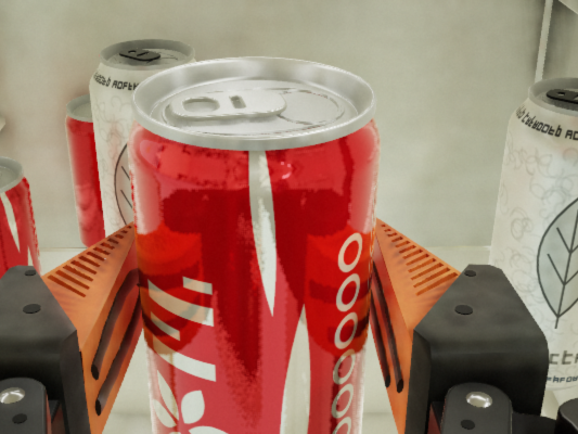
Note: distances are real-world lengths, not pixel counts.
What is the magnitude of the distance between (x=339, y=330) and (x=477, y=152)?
429mm

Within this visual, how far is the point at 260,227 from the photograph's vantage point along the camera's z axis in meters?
0.159

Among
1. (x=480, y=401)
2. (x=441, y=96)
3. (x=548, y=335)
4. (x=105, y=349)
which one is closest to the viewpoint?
(x=480, y=401)

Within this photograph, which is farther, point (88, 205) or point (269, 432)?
point (88, 205)

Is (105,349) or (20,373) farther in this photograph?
(105,349)

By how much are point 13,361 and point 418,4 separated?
0.444 metres

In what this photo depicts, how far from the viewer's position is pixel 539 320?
1.339 ft

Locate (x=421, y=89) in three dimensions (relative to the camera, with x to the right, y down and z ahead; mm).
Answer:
(91, -88, 561)

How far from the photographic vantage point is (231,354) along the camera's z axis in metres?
0.173

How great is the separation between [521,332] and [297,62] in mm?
85

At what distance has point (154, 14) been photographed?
532 mm

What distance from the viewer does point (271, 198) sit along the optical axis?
6.14 inches

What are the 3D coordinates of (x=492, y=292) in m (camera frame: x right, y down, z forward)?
(0.041, 0.015, 0.163)

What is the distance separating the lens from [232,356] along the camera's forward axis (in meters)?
0.174

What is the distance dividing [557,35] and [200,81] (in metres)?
0.408

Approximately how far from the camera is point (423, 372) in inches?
5.85

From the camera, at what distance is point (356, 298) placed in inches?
7.12
